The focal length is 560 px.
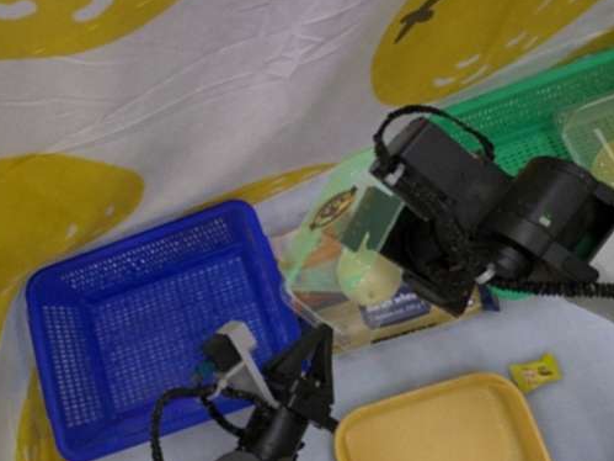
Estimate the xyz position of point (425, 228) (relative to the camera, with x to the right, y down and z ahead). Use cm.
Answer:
(10.1, -0.2, 50.3)

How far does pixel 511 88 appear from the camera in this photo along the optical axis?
78.3 centimetres

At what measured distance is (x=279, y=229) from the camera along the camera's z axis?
860 mm

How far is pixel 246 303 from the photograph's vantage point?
82.5 cm

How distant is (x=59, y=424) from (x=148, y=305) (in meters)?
0.207

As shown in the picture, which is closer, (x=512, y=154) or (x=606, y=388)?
(x=606, y=388)

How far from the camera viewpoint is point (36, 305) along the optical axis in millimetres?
737

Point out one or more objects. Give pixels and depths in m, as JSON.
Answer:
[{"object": "small yellow candy", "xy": [533, 376], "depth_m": 0.785}, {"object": "blue basket", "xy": [87, 446], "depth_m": 0.699}, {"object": "clear plastic container", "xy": [343, 263], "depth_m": 0.493}, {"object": "yellow tray", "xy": [438, 436], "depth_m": 0.780}]

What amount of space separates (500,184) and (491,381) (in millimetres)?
411

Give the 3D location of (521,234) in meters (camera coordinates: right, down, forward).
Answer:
(0.134, 0.003, 0.373)

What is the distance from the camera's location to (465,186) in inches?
16.83

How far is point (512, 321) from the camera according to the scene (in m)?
0.817

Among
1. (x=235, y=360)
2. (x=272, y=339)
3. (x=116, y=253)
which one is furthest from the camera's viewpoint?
(x=272, y=339)

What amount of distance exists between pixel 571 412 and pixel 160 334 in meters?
0.570

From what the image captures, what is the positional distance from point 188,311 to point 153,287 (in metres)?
0.068

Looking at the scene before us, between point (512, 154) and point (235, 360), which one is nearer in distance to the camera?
point (235, 360)

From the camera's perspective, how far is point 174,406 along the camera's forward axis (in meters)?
0.771

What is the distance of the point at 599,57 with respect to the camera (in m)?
0.788
